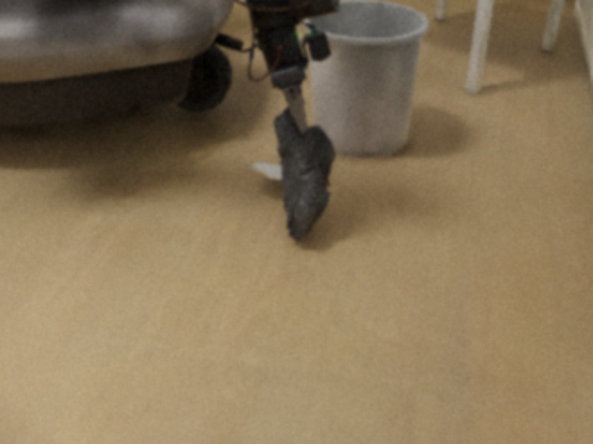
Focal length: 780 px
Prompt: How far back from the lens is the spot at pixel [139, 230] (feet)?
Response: 4.1ft

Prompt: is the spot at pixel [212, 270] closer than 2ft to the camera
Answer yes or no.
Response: no

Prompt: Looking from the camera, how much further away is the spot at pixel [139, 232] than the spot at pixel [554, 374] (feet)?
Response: 0.9ft

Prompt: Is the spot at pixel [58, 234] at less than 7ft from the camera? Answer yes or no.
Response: yes

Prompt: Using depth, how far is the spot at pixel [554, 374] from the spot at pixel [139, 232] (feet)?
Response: 2.1ft

